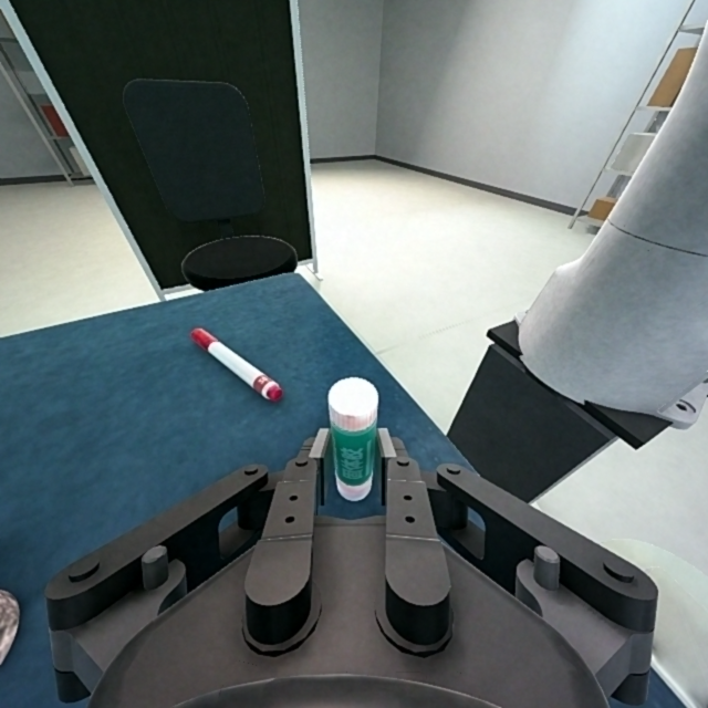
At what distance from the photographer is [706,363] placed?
210mm

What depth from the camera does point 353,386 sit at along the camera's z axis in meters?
0.132

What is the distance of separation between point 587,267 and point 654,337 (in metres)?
0.075

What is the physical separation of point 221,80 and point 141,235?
798 millimetres

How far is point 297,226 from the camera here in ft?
5.633

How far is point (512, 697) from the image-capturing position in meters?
0.040

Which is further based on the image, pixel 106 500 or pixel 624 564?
pixel 106 500

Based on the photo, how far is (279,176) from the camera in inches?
59.30

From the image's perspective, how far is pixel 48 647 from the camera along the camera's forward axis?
0.143m

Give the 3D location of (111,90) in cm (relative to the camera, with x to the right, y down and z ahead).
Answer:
(-94.8, -103.0, 105.9)

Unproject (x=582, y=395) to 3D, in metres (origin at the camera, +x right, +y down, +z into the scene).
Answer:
(0.218, 0.040, 0.258)

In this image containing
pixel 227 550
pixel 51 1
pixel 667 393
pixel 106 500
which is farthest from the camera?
pixel 51 1

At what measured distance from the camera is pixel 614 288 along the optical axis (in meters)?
0.218

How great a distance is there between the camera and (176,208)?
1179 mm

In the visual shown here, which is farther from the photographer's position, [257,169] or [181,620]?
[257,169]

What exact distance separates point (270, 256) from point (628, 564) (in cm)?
125.7

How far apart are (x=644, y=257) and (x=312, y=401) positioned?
285 mm
